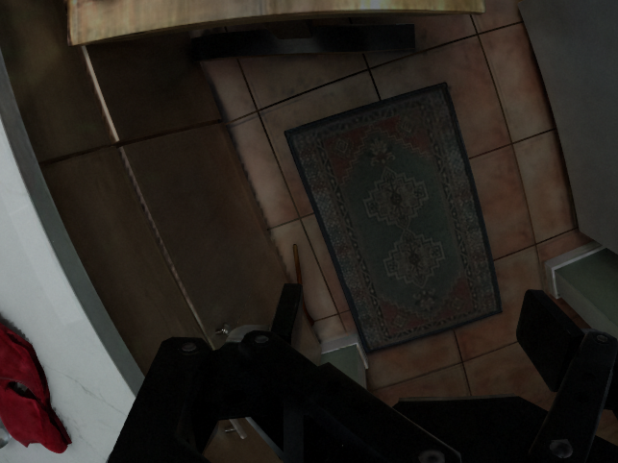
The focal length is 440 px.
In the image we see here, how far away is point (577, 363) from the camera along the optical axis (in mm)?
90

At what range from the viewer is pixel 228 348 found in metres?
0.116

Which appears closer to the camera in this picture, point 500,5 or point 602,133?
point 602,133

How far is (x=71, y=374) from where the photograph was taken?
470 millimetres

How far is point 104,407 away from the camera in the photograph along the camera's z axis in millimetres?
481

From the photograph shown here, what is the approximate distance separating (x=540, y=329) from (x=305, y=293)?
4.259 ft

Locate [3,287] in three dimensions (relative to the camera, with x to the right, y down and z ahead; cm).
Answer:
(-37.4, 7.2, 44.2)

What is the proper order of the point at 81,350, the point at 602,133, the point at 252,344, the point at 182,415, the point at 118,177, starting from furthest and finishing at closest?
1. the point at 602,133
2. the point at 118,177
3. the point at 81,350
4. the point at 252,344
5. the point at 182,415

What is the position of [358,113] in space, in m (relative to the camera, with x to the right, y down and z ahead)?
(0.141, -0.341, 1.229)

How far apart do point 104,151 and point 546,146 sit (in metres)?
1.230

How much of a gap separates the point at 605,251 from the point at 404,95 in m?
0.861

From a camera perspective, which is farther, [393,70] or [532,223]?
[532,223]

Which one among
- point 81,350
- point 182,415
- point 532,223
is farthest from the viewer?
point 532,223

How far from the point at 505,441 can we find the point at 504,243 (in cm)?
137.7

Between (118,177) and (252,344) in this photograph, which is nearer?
(252,344)

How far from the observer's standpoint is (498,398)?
91 millimetres

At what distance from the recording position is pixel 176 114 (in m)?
0.903

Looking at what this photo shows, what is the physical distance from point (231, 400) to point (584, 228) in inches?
54.45

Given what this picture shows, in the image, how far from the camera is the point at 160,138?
783mm

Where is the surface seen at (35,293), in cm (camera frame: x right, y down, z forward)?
(-32.0, 7.5, 43.9)

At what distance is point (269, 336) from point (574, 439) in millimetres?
77

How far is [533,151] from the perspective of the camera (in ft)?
4.012

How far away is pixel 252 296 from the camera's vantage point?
3.287 feet
